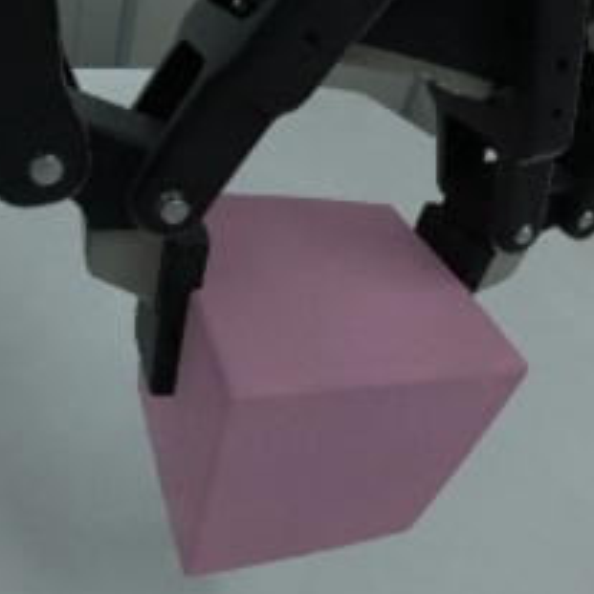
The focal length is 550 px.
The nearer to the camera, of the spot at pixel 35,139 and the pink cube near 325,431, is the spot at pixel 35,139.
The pink cube near 325,431 lies at a distance from the spot at pixel 563,500 of about 269 mm.
The distance from the camera to the spot at pixel 294,546 is 113 mm.
Looking through the camera, the spot at pixel 248,334 is about 84 mm away.
The estimated distance from the spot at pixel 426,552 to the spot at pixel 294,546 is 150 mm.
